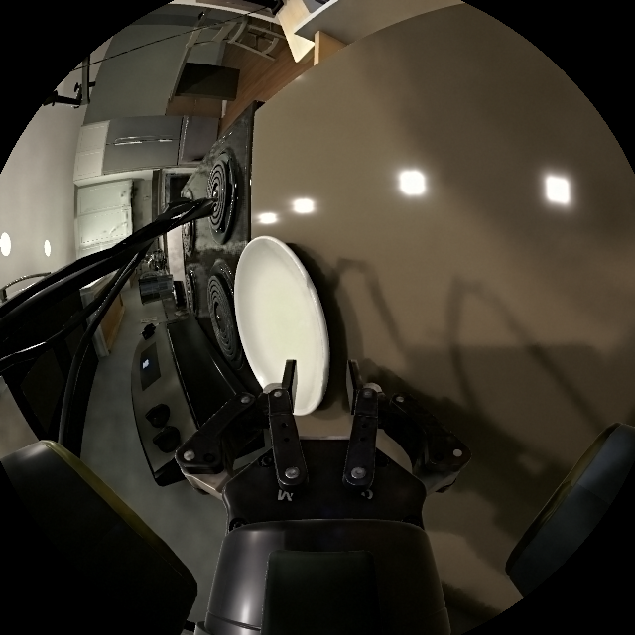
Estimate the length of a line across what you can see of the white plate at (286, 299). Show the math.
Real span: about 19.4 cm
Edge pixels: (259, 236), (304, 415)
Span in the image = sqrt((304 - 259)^2 + (415 - 236)^2) = 185 px
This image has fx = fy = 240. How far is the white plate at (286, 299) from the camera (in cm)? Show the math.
Distance from the camera = focal length * real span / span in the image = 240 * 19.4 / 185 = 25.2 cm
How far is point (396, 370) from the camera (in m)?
0.168
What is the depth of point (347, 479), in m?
0.076
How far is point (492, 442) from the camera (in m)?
0.111
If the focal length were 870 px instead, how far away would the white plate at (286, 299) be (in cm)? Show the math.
Distance from the camera = focal length * real span / span in the image = 870 * 19.4 / 185 = 91.2 cm
